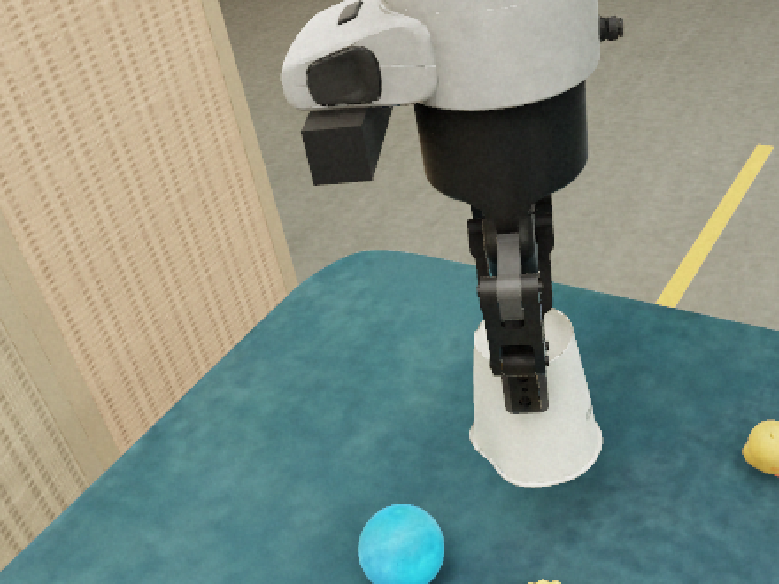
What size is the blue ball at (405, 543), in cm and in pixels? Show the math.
True size: about 4.8 cm
Edges: (370, 580), (431, 518)
Size in the image = sqrt((431 - 370)^2 + (580 - 518)^2) = 87 px
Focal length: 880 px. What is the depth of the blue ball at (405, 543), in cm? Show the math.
Depth = focal length * true size / size in the image = 880 * 4.8 / 87 = 48.6 cm
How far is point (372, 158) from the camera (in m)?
0.367
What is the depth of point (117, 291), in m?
1.276
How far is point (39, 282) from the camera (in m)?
1.157
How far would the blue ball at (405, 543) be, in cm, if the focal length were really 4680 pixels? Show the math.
Depth = focal length * true size / size in the image = 4680 * 4.8 / 87 = 258.2 cm
